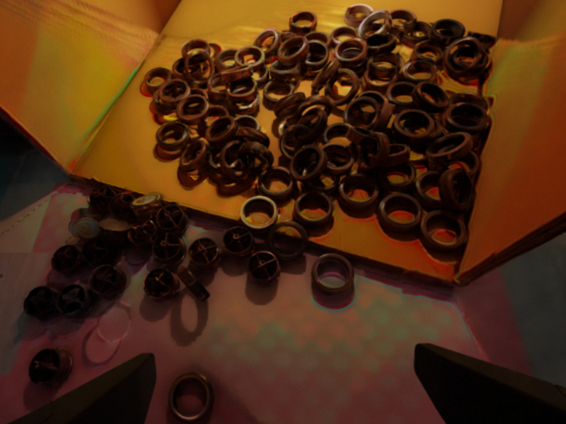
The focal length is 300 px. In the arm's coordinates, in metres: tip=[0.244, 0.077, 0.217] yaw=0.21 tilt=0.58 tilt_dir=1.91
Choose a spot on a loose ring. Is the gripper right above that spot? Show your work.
Loose ring: pixel (210, 402)
Where the gripper would land: (282, 370)
Offset right in the picture ≈ -0.052 m
Offset up in the picture ≈ -0.019 m
Picture right, in the arm's axes = (cos(yaw), sin(yaw)) = (cos(0.21), sin(0.21)) = (0.978, 0.208)
Picture up, in the arm's axes = (-sin(yaw), cos(yaw)) = (-0.208, 0.978)
Move = offset right × picture right + offset up × picture up = -0.052 × (0.978, 0.208) + (-0.019) × (-0.208, 0.978) = (-0.047, -0.029) m
New position = tip + move = (0.244, 0.077) + (-0.047, -0.029) = (0.197, 0.048) m
Length of the move = √((-0.047)² + (-0.029)²) = 0.055 m
Lined up (within 0.02 m)? 0.055 ≥ 0.02, so no
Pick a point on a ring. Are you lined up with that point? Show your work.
Ring: pixel (233, 98)
Where the gripper would land: (282, 370)
Offset right in the picture ≈ -0.028 m
Offset up in the picture ≈ 0.253 m
Picture right, in the arm's axes = (cos(yaw), sin(yaw)) = (cos(0.21), sin(0.21)) = (0.978, 0.208)
Picture up, in the arm's axes = (-sin(yaw), cos(yaw)) = (-0.208, 0.978)
Move = offset right × picture right + offset up × picture up = -0.028 × (0.978, 0.208) + 0.253 × (-0.208, 0.978) = (-0.080, 0.242) m
New position = tip + move = (0.244, 0.077) + (-0.080, 0.242) = (0.164, 0.319) m
Length of the move = √((-0.080)² + 0.242²) = 0.255 m
Lined up (within 0.02 m)? 0.255 ≥ 0.02, so no
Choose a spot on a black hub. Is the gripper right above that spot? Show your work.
Black hub: pixel (42, 309)
Where the gripper would land: (282, 370)
Offset right in the picture ≈ -0.199 m
Offset up in the picture ≈ 0.054 m
Picture right, in the arm's axes = (cos(yaw), sin(yaw)) = (cos(0.21), sin(0.21)) = (0.978, 0.208)
Picture up, in the arm's axes = (-sin(yaw), cos(yaw)) = (-0.208, 0.978)
Move = offset right × picture right + offset up × picture up = -0.199 × (0.978, 0.208) + 0.054 × (-0.208, 0.978) = (-0.206, 0.011) m
New position = tip + move = (0.244, 0.077) + (-0.206, 0.011) = (0.038, 0.088) m
Length of the move = √((-0.206)² + 0.011²) = 0.206 m
Lined up (within 0.02 m)? 0.206 ≥ 0.02, so no
